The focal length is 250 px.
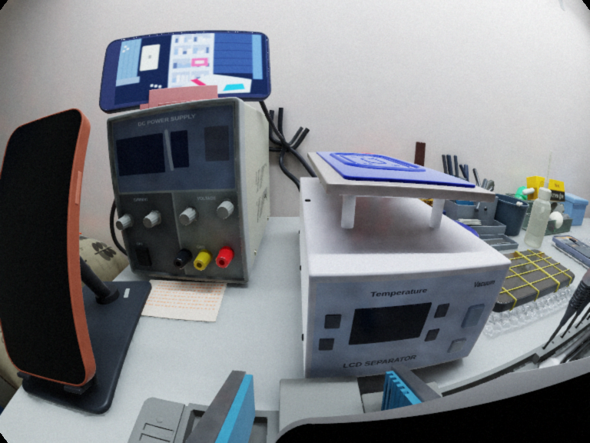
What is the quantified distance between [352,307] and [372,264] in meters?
0.019

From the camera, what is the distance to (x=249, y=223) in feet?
0.683

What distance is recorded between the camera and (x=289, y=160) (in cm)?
35.6

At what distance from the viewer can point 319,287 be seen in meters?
0.092

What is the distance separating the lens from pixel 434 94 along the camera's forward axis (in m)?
0.321

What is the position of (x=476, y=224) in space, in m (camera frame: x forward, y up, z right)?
(0.296, -0.005, 0.264)

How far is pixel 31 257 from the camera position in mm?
73

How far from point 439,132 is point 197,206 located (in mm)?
373

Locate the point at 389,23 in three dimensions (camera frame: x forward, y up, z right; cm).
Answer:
(28.2, 30.6, 14.5)

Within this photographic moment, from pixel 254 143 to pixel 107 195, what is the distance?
333mm

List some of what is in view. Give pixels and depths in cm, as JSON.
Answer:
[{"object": "bench power supply", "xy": [167, 213], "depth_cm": 18.5}, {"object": "phone", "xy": [215, 55], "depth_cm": 19.3}, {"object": "screen separator machine", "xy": [401, 274], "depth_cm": 9.0}, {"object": "printed sheet", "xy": [188, 307], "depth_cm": 17.1}]

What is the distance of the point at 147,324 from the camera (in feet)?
0.491

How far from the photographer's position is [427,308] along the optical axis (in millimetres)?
96

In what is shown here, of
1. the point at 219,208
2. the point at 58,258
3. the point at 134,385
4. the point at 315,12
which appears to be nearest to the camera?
the point at 58,258

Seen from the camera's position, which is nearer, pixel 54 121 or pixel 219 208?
pixel 54 121

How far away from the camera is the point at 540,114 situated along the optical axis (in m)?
0.319

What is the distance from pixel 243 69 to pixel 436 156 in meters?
0.322
